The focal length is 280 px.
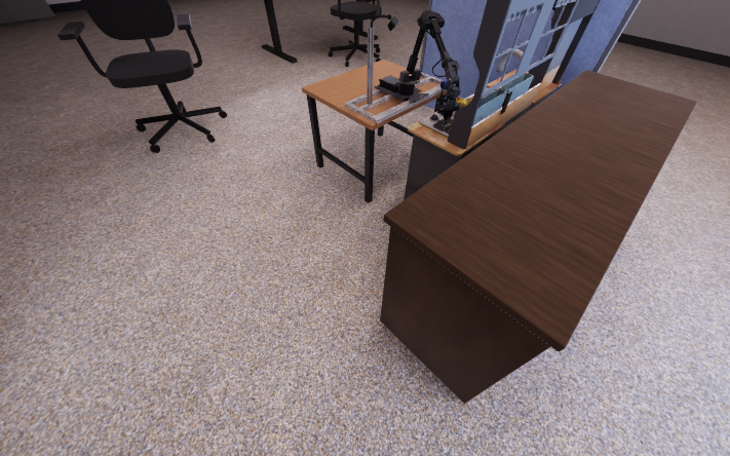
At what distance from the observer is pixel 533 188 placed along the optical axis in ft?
2.604

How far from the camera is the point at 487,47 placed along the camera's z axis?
0.907m

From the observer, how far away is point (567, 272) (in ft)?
1.999

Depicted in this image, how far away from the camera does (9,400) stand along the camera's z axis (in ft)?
3.433

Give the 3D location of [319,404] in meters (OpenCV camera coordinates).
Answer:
(-0.163, 0.644, 1.030)

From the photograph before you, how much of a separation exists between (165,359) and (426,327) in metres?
1.031

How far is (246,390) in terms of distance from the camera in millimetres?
1060

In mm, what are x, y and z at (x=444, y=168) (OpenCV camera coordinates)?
(375, -277, 1309)

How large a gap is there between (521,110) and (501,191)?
90.5 cm

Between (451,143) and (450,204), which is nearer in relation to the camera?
(450,204)

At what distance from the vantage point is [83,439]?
970mm

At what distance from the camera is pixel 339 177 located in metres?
1.881

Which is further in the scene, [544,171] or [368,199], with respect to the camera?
[368,199]

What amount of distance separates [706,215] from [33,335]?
3544mm

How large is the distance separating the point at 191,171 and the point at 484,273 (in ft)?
6.516

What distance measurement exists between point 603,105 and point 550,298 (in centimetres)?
106.2

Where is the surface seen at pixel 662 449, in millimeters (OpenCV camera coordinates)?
(1026, 761, 934)

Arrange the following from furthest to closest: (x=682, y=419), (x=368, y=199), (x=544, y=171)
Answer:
(x=368, y=199), (x=682, y=419), (x=544, y=171)

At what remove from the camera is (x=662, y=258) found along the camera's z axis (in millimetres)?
1455

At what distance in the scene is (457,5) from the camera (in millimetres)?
1888

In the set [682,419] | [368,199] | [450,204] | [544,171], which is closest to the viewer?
[450,204]

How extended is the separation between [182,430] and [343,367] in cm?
57.7

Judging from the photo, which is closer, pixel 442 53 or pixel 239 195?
pixel 442 53
